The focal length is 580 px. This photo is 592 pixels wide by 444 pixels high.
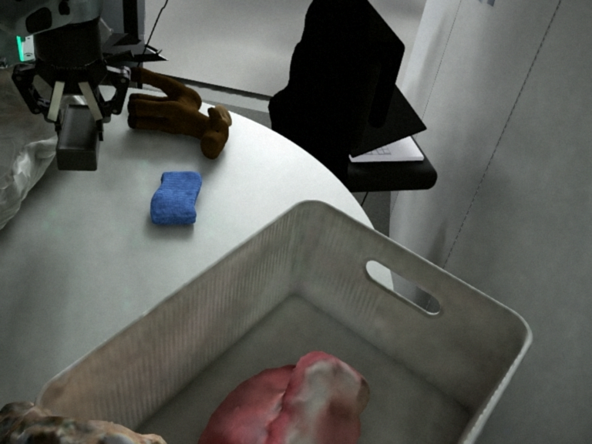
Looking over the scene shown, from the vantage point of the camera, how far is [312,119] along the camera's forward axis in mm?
1440

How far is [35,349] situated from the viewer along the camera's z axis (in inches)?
25.99

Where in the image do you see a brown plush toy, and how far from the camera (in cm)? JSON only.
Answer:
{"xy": [178, 98], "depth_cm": 102.1}

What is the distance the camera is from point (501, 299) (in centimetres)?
103.8

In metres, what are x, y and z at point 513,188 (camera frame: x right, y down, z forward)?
(0.408, -0.063, 1.095)

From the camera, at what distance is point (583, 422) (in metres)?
0.685

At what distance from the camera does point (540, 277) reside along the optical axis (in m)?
0.891

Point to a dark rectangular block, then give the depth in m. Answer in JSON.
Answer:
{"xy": [80, 130], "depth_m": 0.780}

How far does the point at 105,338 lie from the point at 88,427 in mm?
282

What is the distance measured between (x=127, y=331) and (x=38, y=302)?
264 mm

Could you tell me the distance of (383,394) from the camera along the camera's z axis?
0.676 meters

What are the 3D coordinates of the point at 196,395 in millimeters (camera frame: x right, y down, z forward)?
(-110, 190, 641)

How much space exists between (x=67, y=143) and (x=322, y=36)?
0.752 m

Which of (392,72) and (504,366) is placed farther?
(392,72)

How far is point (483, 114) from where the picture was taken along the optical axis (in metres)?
1.420

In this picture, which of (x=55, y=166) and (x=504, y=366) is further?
(x=55, y=166)

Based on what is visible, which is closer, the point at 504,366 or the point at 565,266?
the point at 504,366

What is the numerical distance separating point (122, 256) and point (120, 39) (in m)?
0.648

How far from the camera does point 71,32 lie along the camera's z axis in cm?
65.9
